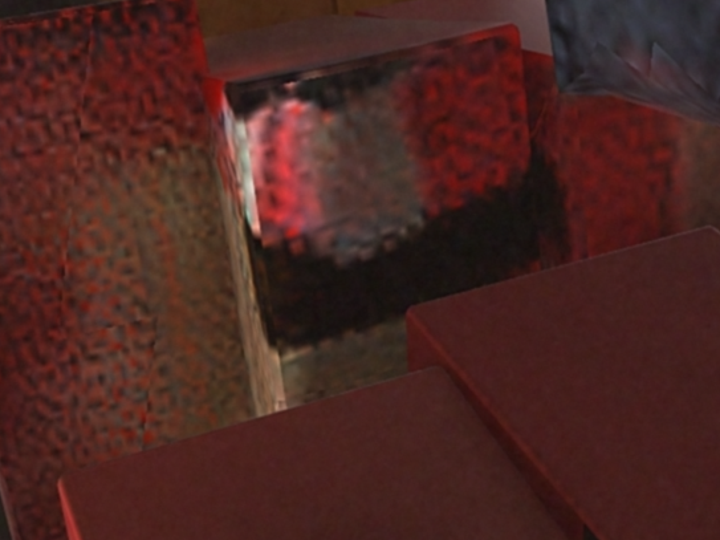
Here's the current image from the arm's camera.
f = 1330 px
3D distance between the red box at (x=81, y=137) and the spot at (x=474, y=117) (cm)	7.5
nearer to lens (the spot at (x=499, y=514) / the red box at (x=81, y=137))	spot at (x=499, y=514)
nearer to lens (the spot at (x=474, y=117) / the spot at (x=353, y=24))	spot at (x=474, y=117)
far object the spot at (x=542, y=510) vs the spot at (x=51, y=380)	spot at (x=51, y=380)
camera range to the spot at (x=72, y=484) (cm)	17.2
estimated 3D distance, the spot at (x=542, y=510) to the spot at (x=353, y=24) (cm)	17.8
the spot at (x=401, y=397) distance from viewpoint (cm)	18.5
